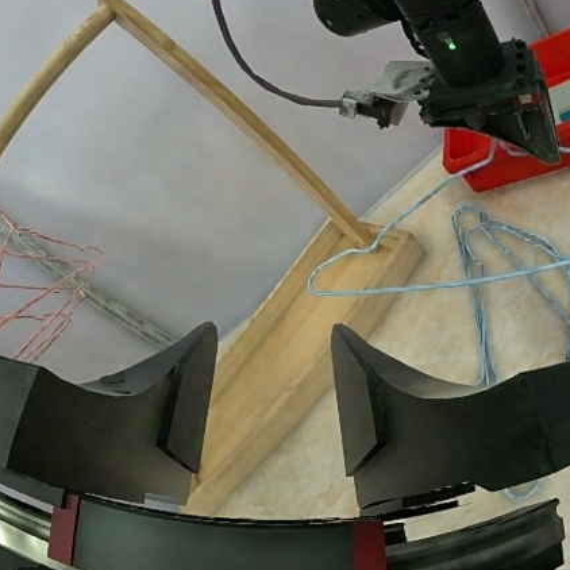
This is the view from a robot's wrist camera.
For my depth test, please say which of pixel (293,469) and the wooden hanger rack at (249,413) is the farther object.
wooden hanger rack at (249,413)
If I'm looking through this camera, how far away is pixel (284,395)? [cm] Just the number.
45.4
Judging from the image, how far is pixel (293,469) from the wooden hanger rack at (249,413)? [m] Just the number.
0.158
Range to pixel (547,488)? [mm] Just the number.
190
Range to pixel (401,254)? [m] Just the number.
0.452
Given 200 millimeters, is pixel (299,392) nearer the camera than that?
nope
